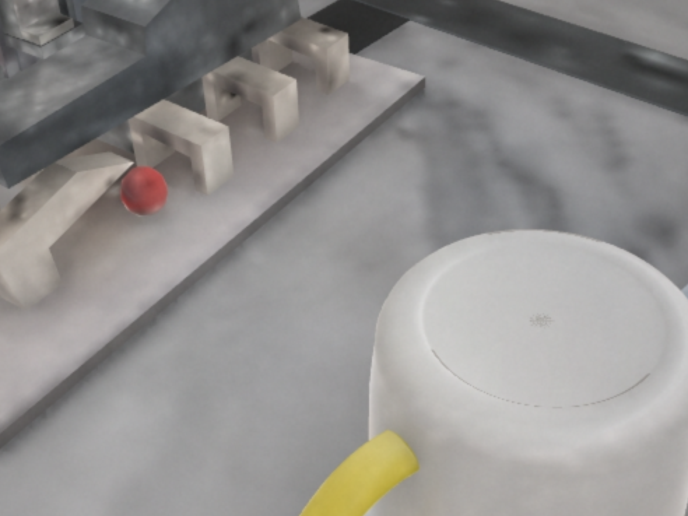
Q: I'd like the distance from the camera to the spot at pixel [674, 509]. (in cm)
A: 27.8 cm
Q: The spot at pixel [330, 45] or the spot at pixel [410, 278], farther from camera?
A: The spot at pixel [330, 45]
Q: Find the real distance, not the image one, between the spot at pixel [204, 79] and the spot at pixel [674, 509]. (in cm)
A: 30.4 cm
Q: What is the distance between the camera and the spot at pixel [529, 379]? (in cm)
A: 26.2 cm
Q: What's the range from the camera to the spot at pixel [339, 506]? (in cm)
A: 26.4 cm
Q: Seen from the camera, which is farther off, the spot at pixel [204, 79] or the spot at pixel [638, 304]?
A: The spot at pixel [204, 79]
